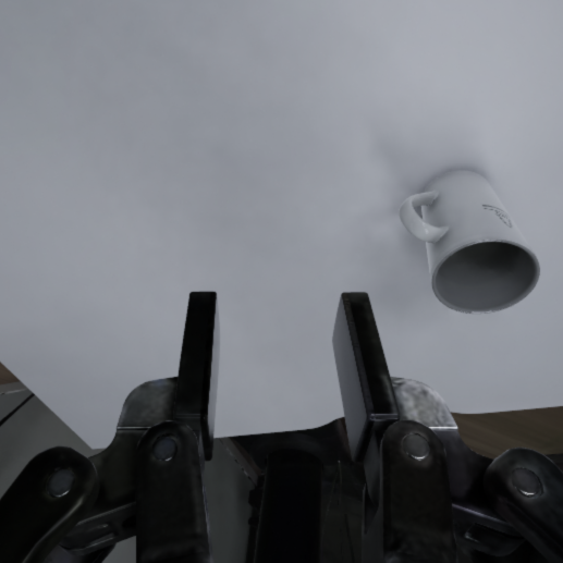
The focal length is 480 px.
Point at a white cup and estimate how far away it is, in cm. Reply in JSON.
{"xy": [489, 256], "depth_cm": 46.2}
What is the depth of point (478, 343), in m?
0.634
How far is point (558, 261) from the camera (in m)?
0.536
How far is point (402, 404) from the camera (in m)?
0.104
